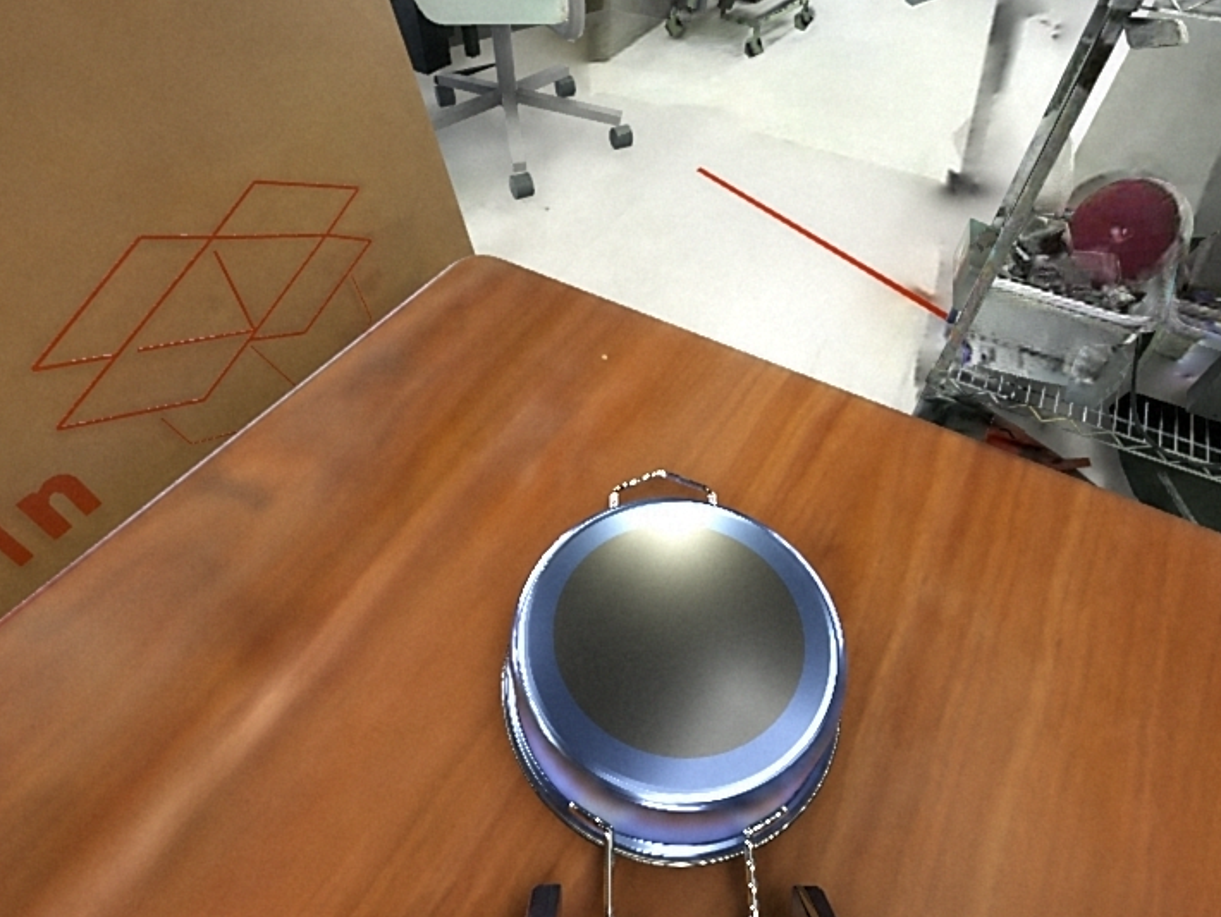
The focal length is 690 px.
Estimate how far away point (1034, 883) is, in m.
0.173
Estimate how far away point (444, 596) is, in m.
0.224
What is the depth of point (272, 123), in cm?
27.4
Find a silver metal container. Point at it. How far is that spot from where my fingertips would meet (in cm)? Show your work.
Where the fingertips would meet: pixel (676, 915), depth ≈ 16.0 cm
Silver metal container: pixel (736, 720), depth ≈ 16.6 cm
Forward = object depth - fingertip depth = 16.6 - 16.0 = 0.6 cm
Right of the fingertips ≈ 1.5 cm
Down from the fingertips ≈ -4.3 cm
Total distance = √(forward² + right² + down²) = √(0.6² + 1.5² + (-4.3)²) = 4.6 cm
